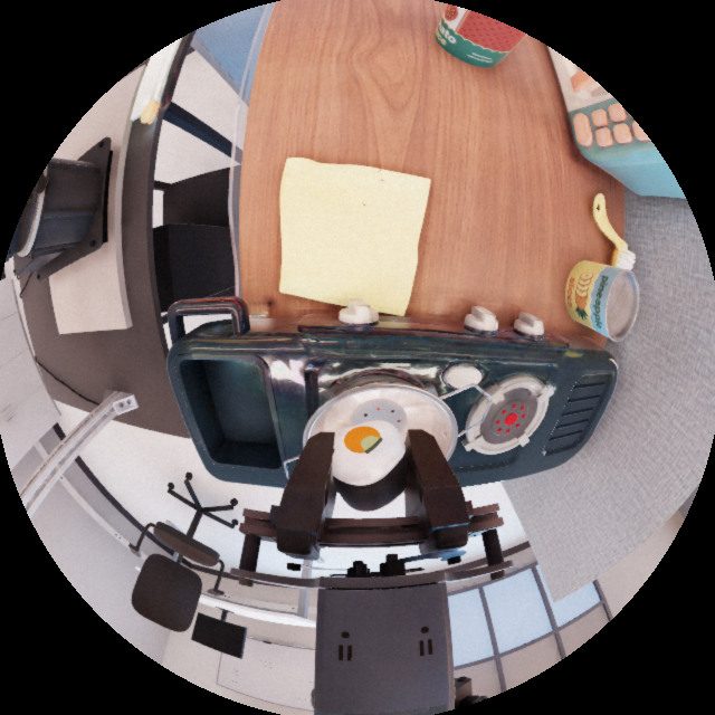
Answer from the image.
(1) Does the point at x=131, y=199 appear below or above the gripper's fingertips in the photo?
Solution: In the photo, the point at x=131, y=199 is above the gripper's fingertips.
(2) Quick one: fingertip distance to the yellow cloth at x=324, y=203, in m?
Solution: Around 0.150m to the yellow cloth.
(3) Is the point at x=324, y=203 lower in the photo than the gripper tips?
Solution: No.
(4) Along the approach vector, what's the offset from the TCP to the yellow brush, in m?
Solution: Close to 0.107m.
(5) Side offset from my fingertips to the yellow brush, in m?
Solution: From here, 0.264m to the right.
